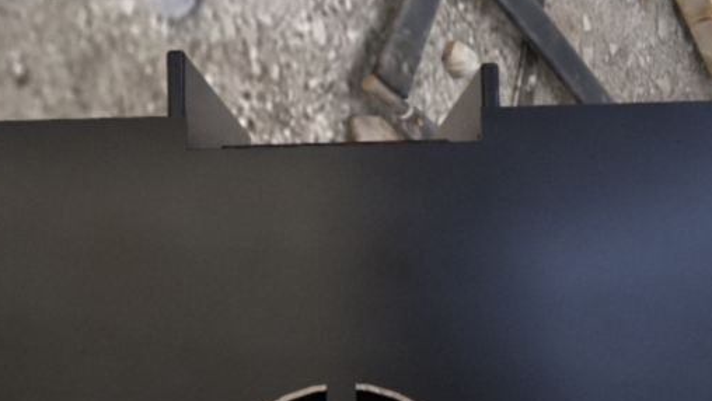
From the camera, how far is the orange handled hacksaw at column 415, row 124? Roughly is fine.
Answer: 30 cm
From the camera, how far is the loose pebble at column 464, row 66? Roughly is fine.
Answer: 34 cm
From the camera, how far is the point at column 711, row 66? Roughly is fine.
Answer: 53 cm
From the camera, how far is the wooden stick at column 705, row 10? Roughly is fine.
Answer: 49 cm
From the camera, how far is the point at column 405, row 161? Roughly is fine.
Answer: 6 cm
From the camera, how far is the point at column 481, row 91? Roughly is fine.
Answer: 6 cm
